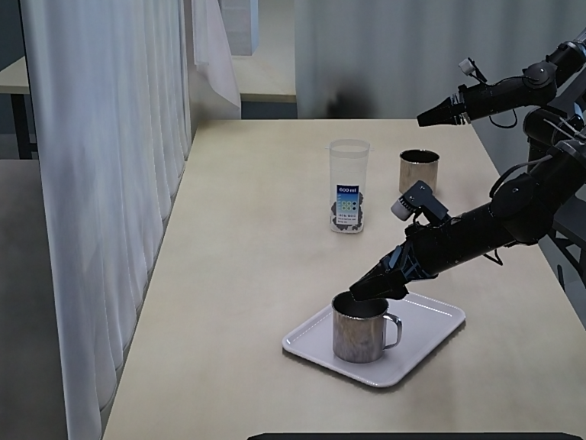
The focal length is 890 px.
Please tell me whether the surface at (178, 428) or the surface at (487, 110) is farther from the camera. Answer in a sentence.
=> The surface at (487, 110) is farther.
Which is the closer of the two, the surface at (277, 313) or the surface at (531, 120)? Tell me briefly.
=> The surface at (277, 313).
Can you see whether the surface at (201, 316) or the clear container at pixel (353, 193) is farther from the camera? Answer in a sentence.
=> That would be the clear container at pixel (353, 193).
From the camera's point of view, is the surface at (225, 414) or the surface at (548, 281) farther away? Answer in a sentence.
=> The surface at (548, 281), it's more distant.
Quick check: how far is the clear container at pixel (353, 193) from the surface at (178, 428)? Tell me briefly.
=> Somewhere around 0.64 m.
